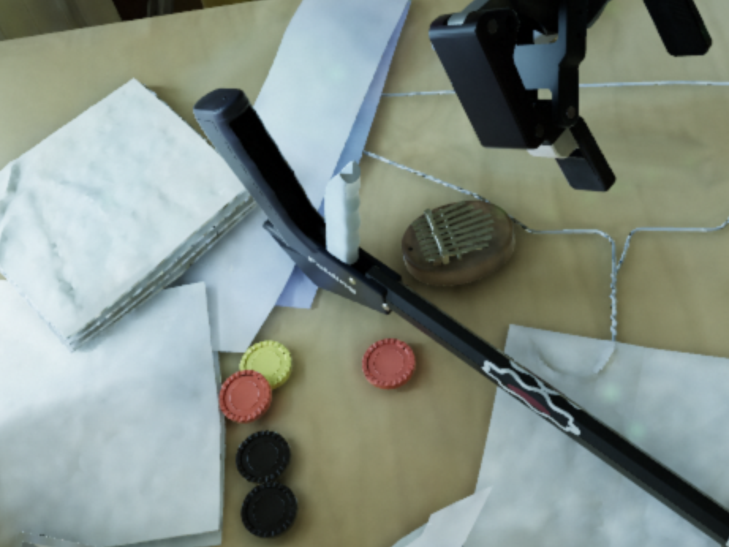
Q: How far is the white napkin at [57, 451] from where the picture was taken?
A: I'd estimate 25.8 inches.
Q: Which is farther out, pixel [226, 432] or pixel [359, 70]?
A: That's pixel [359, 70].
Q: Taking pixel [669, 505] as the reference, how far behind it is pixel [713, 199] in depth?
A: Around 5.1 inches, I think.
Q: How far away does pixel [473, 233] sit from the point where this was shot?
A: Looks like 26.9 inches.
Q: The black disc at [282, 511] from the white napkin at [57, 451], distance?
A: Around 5.5 inches.
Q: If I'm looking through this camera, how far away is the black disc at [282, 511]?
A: About 24.7 inches.
